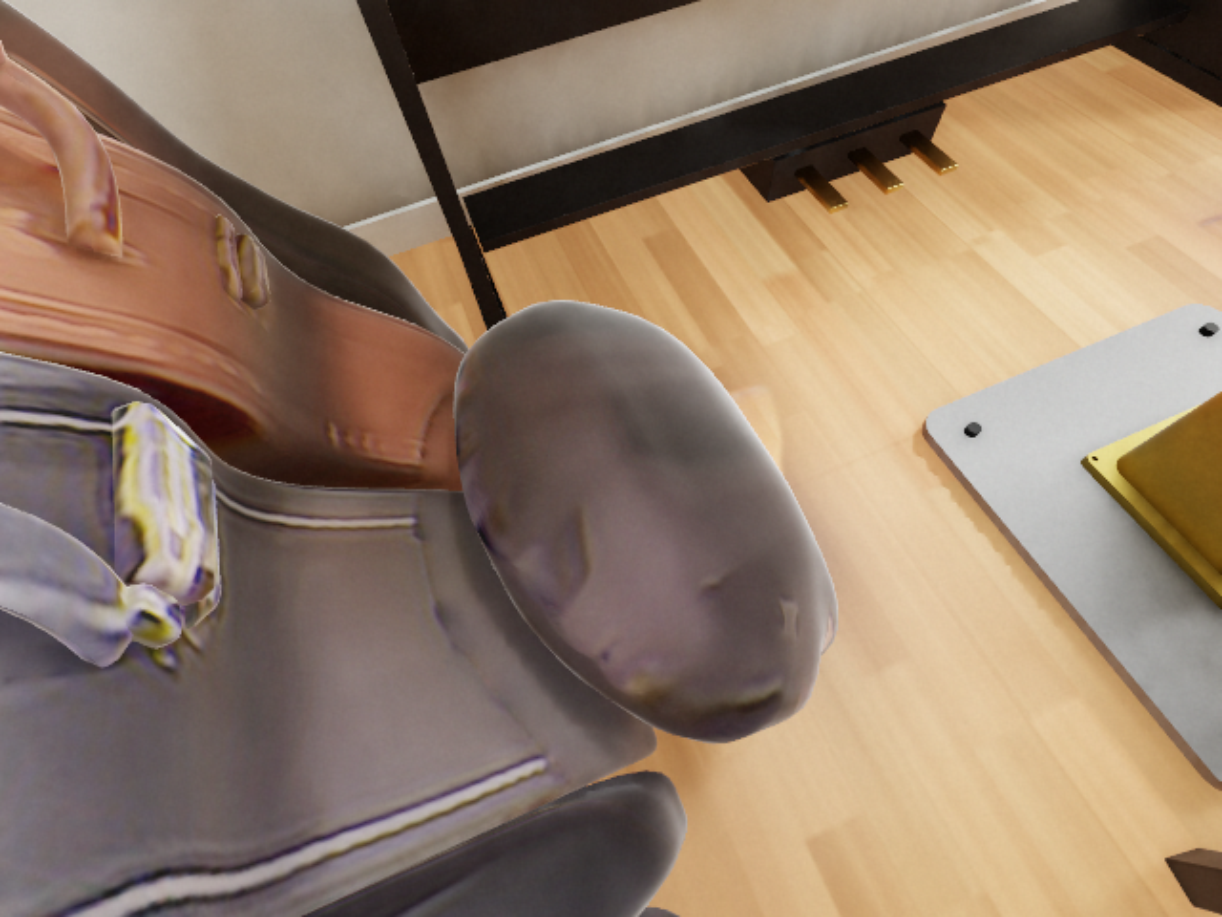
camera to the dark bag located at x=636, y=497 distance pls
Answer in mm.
270
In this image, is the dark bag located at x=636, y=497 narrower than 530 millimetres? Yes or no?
yes
